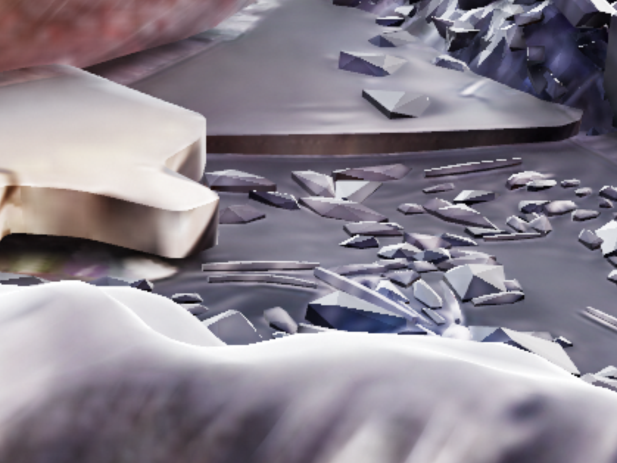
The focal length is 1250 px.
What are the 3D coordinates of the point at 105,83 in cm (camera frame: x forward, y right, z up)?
(53.0, -8.7, 6.3)

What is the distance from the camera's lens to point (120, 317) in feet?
0.789

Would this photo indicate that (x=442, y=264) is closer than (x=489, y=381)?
No

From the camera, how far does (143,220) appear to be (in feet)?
1.342

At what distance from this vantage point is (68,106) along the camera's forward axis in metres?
0.490

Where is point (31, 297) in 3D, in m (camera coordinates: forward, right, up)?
(0.246, -0.055, -0.013)

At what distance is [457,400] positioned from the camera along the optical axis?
217 millimetres

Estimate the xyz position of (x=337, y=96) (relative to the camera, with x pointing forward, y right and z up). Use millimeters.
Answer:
(576, 14, 62)

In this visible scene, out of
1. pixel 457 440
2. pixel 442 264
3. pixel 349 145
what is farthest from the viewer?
pixel 349 145

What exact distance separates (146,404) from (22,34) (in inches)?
12.39

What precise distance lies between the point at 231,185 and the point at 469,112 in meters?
0.129

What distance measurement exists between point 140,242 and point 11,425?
0.666ft

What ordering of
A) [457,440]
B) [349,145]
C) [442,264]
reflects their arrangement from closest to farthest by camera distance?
[457,440], [442,264], [349,145]

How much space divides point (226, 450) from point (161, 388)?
16 mm

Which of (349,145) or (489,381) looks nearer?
(489,381)

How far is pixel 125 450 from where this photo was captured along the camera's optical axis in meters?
0.217

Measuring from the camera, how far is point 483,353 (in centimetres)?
25.1

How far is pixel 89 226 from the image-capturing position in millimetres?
415

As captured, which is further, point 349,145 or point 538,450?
point 349,145

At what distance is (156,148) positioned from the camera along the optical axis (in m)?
0.453

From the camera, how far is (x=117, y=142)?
0.454 meters
